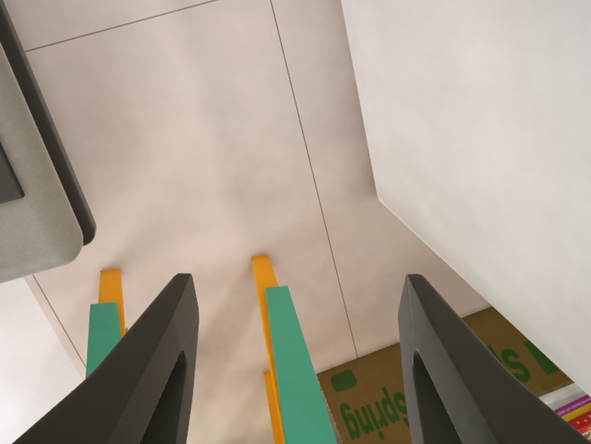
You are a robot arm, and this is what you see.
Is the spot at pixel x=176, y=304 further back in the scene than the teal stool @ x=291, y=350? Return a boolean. false
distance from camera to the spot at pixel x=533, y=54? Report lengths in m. That's 0.468 m.
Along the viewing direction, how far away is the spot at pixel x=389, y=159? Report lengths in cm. Approximately 93.9 cm.
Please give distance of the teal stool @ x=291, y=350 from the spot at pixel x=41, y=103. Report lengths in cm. Best guess: 55.7 cm.
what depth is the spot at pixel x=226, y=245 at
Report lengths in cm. Looks like 108.4 cm.
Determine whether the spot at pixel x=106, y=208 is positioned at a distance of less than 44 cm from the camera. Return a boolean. false
